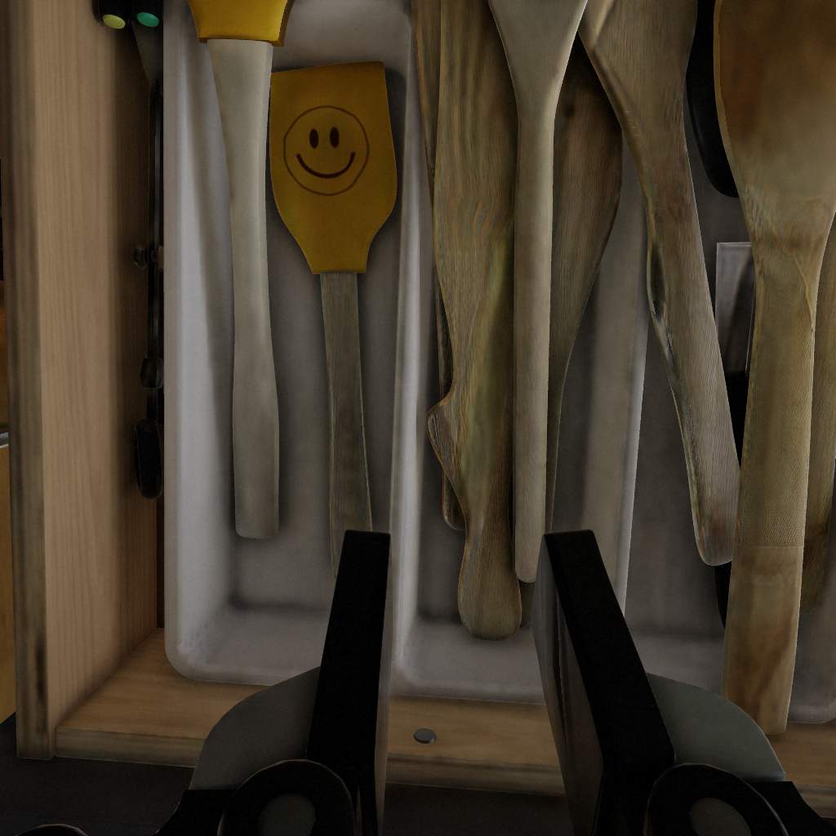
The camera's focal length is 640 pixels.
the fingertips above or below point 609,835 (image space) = above
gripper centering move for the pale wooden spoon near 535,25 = 0.033 m to the right / 0.082 m up
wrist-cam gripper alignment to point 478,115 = 0.015 m to the right / 0.054 m up
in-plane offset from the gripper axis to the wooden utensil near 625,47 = 0.066 m to the right / 0.076 m up
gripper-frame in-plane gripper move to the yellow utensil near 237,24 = 0.074 m to the left / 0.084 m up
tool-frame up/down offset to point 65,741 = 0.153 m down
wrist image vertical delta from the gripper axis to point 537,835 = 0.156 m down
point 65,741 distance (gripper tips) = 0.221 m
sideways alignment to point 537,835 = 0.033 m to the right
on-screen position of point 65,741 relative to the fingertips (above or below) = below
